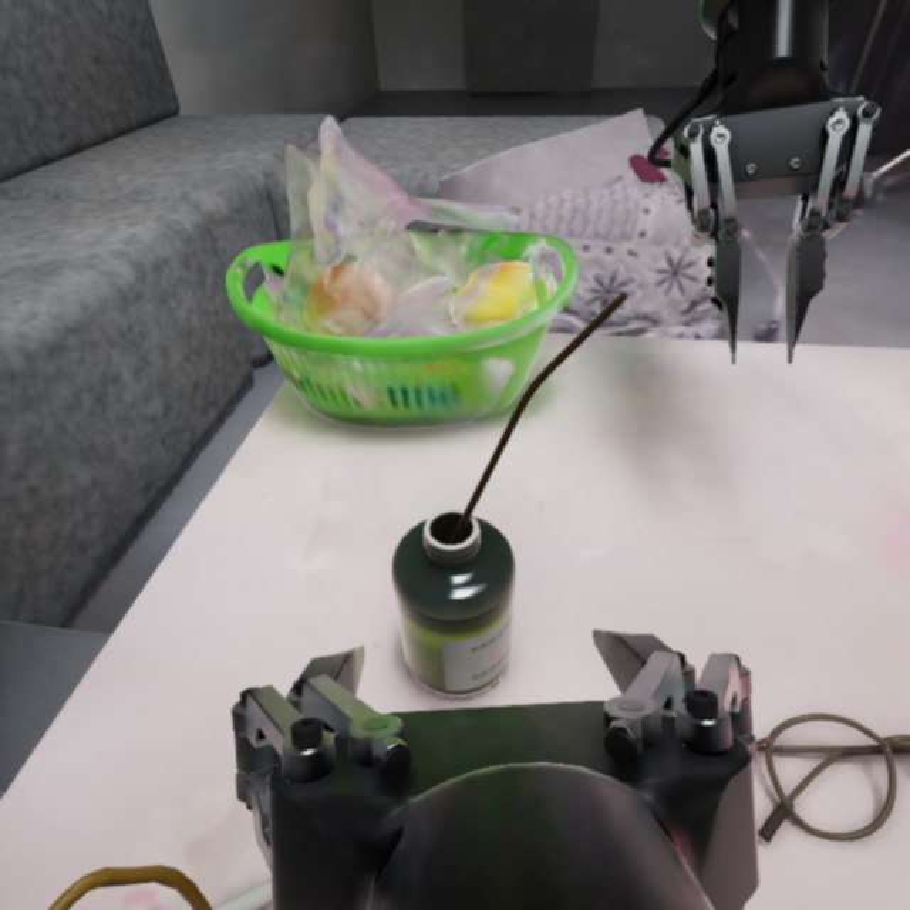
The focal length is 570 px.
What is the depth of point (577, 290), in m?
1.102
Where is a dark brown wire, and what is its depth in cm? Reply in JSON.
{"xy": [573, 343], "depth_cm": 22.5}
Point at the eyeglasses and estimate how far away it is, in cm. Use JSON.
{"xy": [769, 823], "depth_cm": 24.4}
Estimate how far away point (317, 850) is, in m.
0.096
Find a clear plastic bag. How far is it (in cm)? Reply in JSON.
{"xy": [353, 221], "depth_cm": 35.2}
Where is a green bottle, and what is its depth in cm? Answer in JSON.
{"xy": [431, 602], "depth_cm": 24.8}
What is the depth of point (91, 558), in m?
0.898
